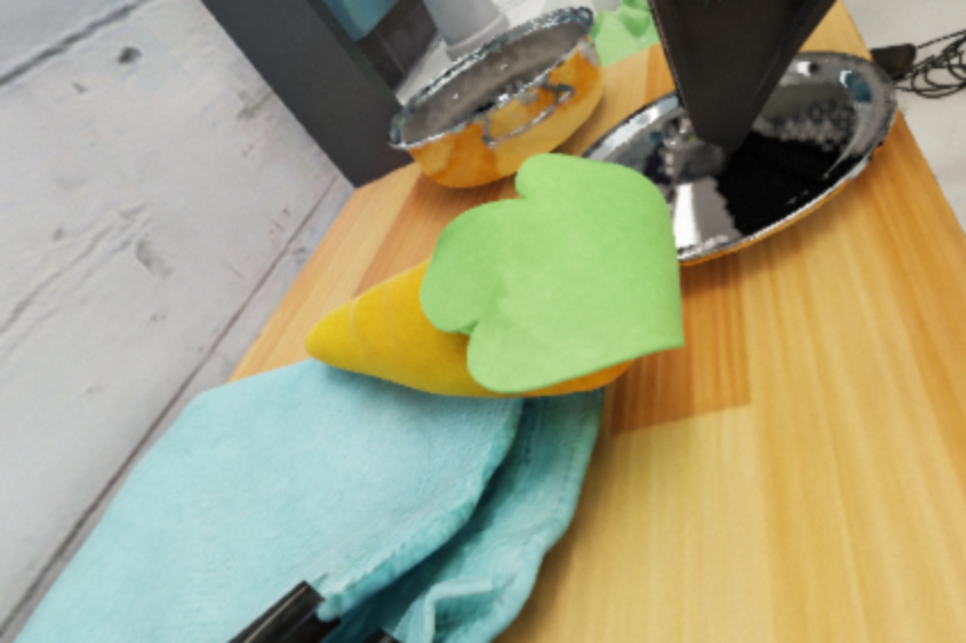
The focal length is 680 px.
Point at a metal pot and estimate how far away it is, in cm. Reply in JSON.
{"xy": [488, 115], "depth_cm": 24.3}
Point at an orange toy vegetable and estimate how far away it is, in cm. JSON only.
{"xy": [580, 316], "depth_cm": 10.4}
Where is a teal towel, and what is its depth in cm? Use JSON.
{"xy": [289, 506], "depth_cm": 16.6}
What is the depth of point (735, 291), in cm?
15.8
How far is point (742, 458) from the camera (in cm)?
12.4
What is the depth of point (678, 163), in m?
0.189
